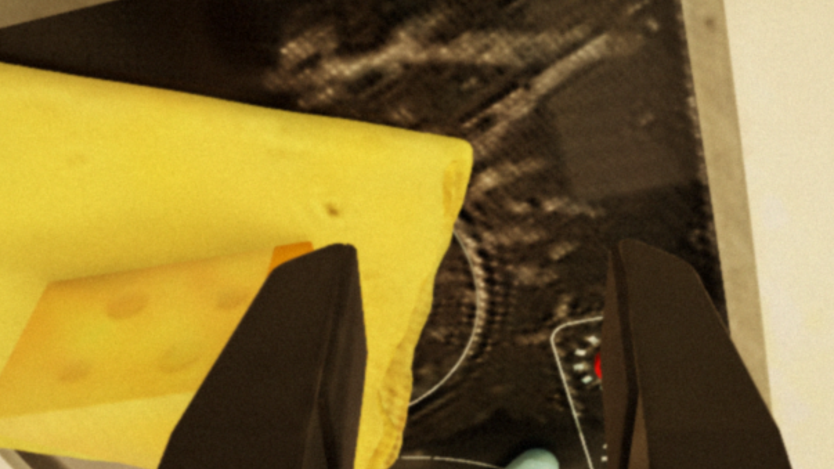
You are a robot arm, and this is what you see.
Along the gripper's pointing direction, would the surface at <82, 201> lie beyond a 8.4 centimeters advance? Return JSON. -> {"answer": false}
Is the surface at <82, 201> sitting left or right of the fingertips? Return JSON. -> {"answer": "left"}
